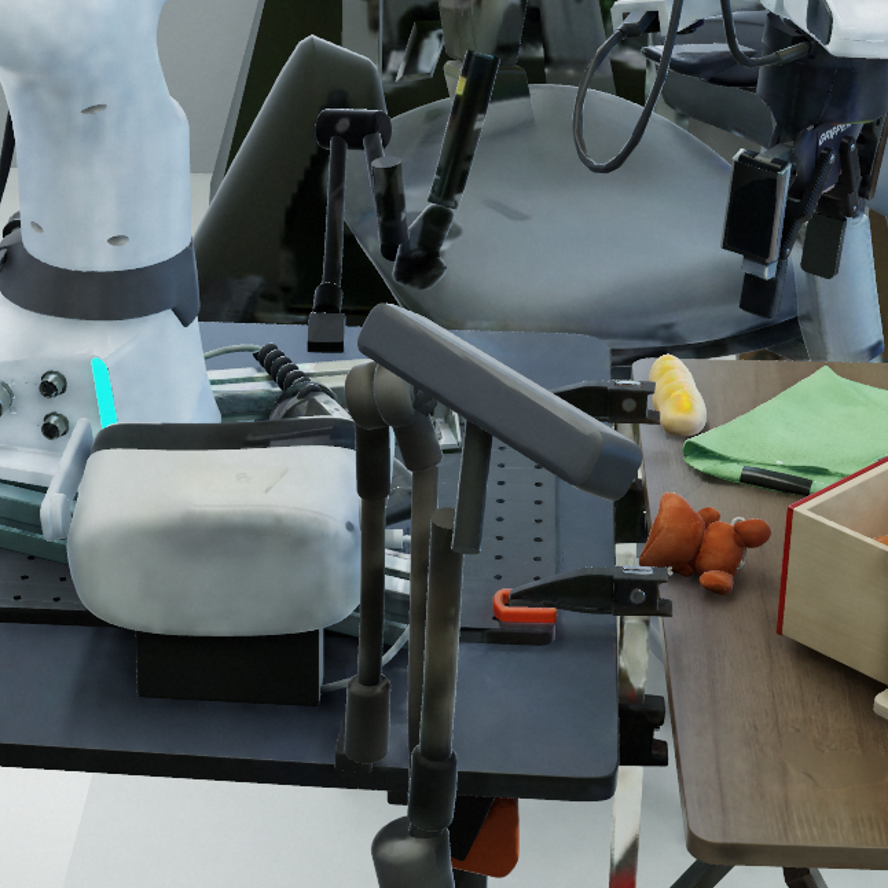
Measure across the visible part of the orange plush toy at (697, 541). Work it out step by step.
Actual size ≈ 6.5 cm
Edges: (651, 525), (746, 559)
Apparent size = sqrt((746 - 651)^2 + (559 - 525)^2) = 101 px
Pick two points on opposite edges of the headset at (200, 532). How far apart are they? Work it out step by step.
Actual size ≈ 12.5 cm
Edges: (200, 423), (201, 636)
Apparent size = sqrt((201 - 200)^2 + (636 - 423)^2) = 213 px
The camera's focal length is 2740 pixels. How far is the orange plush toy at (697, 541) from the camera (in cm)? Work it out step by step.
Depth = focal length * actual size / apparent size = 2740 * 6.5 / 101 = 176.3 cm
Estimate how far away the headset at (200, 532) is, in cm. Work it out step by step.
Depth = focal length * actual size / apparent size = 2740 * 12.5 / 213 = 160.8 cm
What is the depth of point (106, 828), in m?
2.782
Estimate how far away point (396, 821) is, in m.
1.452
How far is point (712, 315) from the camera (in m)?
2.633
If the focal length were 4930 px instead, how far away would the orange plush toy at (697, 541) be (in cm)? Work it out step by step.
Depth = focal length * actual size / apparent size = 4930 * 6.5 / 101 = 317.3 cm
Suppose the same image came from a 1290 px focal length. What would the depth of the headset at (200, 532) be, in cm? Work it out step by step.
Depth = focal length * actual size / apparent size = 1290 * 12.5 / 213 = 75.7 cm
